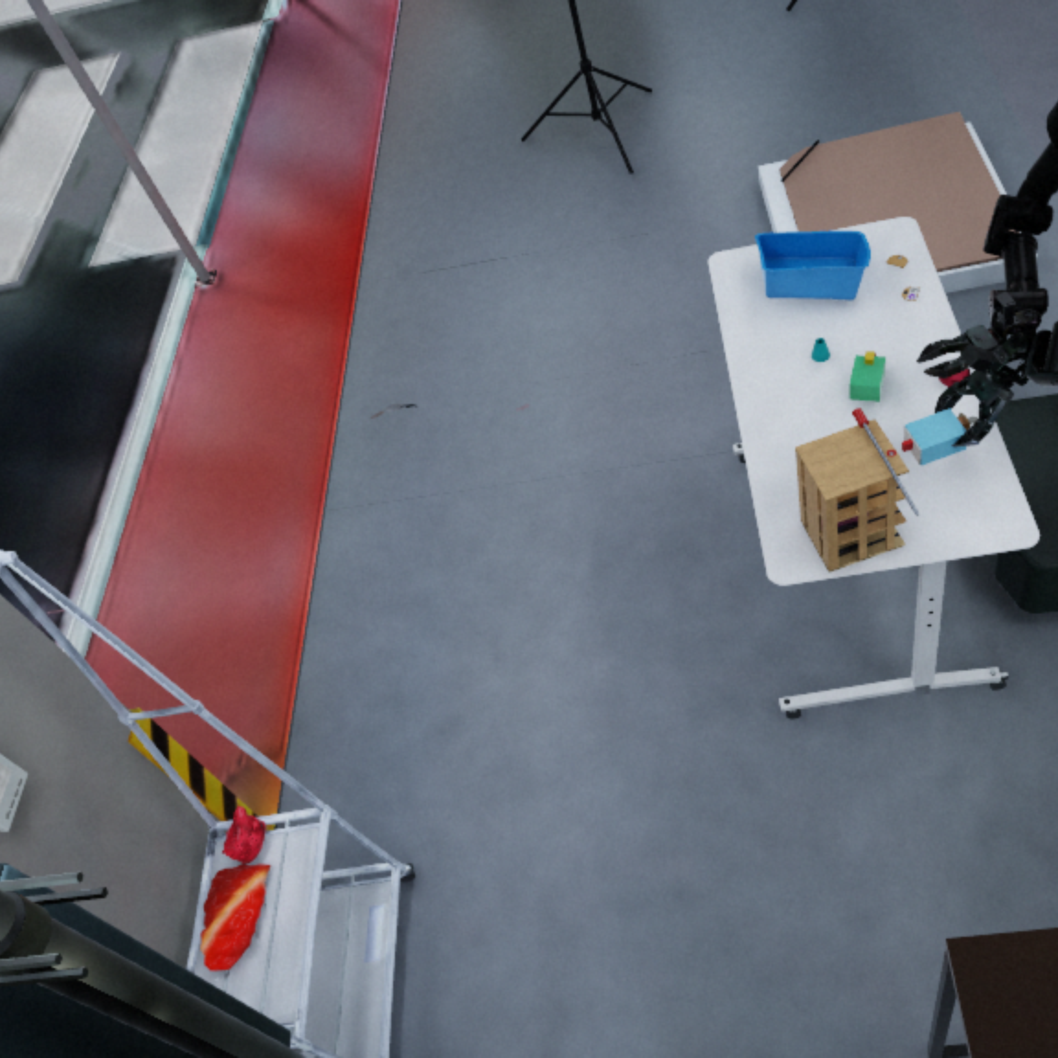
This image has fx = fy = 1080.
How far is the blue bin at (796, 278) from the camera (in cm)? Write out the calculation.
Physical span ≈ 28.6 cm
Opposite edges: (760, 266), (868, 266)
Span in the image = 868 - 760 = 108 px
Distance = focal length * physical span / span in the image = 1080 * 28.6 / 108 = 286.0 cm
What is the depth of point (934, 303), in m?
2.858
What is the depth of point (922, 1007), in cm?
255.7
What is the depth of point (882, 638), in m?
3.172
